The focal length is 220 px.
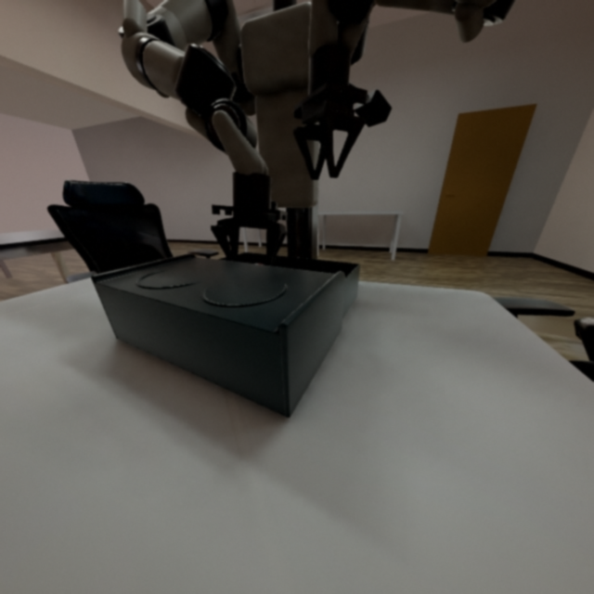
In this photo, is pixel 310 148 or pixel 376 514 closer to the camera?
pixel 376 514

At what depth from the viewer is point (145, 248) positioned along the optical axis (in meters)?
1.35

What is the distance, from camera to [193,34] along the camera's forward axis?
46.6 cm

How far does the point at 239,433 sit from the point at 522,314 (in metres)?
0.79

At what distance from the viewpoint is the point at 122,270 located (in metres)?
0.26

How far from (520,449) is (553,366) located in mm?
127

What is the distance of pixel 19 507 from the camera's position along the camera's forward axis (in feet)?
0.38

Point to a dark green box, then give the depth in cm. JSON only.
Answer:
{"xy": [163, 313], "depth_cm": 18.9}

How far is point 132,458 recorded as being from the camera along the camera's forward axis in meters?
0.14

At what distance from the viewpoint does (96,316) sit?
32.2 centimetres

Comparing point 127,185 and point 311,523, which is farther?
point 127,185

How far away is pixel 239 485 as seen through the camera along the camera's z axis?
0.406 ft

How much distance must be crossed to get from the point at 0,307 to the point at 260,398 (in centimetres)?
50.3

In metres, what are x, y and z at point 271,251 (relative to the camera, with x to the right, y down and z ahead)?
(-0.039, -0.070, 0.326)

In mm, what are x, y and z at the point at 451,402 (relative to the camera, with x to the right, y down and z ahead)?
(124, 84, 172)

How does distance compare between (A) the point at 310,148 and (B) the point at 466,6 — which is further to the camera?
(A) the point at 310,148

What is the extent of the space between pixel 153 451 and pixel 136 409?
1.81 inches

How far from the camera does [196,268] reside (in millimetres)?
277
